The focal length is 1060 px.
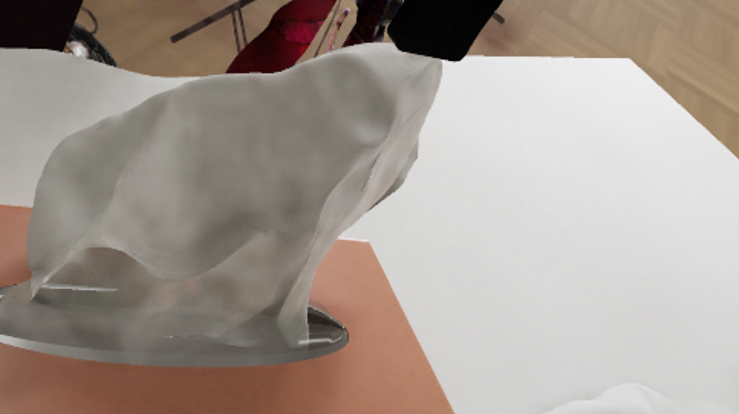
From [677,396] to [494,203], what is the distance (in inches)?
7.35

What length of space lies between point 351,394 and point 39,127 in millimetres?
314

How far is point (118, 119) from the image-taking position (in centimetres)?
36.2

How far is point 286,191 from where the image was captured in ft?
1.25

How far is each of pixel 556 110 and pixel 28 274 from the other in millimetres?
716

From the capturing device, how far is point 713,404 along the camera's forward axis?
771 mm

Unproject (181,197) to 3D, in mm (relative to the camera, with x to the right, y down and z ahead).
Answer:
(-67, -3, 371)

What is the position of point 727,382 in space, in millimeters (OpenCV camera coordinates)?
(254, 125, 802)

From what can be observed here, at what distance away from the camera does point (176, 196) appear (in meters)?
0.37

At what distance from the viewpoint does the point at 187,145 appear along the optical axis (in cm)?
36.9

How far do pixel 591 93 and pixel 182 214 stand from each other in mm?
775

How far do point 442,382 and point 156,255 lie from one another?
0.31 meters

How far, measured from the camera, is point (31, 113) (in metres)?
0.63

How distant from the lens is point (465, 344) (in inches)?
26.84

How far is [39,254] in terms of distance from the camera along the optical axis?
0.34m

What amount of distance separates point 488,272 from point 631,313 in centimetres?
12.4

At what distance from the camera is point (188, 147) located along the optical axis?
36.9 cm

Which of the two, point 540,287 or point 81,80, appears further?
point 540,287

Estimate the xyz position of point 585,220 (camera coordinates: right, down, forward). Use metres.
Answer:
(0.172, 0.010, 0.879)
